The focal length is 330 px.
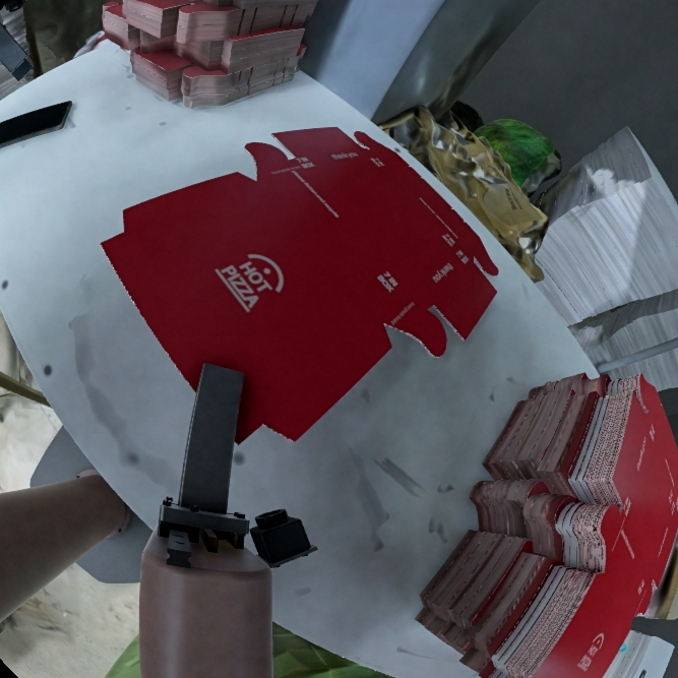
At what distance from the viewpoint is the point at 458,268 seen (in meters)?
0.322

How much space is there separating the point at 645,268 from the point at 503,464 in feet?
2.611

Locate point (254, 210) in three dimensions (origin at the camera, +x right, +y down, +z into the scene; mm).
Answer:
(-63, -94, 227)

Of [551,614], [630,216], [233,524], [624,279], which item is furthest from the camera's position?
[624,279]

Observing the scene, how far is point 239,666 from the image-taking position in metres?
0.060

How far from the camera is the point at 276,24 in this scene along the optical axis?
1.071 feet

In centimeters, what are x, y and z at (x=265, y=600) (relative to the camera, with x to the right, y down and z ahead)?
(-2.4, 8.1, 7.9)

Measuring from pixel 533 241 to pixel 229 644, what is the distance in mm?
794

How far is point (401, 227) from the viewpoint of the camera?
30.5 centimetres

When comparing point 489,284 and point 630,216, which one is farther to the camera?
point 630,216

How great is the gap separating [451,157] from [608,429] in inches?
26.44

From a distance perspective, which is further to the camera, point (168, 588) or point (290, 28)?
point (290, 28)

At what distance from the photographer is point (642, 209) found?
0.522 meters

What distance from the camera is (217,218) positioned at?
209 millimetres

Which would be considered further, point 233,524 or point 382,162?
point 382,162

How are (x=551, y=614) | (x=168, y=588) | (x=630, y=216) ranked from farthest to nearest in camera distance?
1. (x=630, y=216)
2. (x=551, y=614)
3. (x=168, y=588)

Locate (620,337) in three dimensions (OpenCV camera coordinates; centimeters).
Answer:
(139.8, 0.0, 122.9)

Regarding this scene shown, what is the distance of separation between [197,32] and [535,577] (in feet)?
2.285

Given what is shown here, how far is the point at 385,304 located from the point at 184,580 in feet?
0.714

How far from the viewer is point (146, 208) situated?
185 millimetres

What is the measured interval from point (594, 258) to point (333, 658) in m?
1.132

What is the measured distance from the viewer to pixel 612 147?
0.646m

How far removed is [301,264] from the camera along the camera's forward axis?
226mm
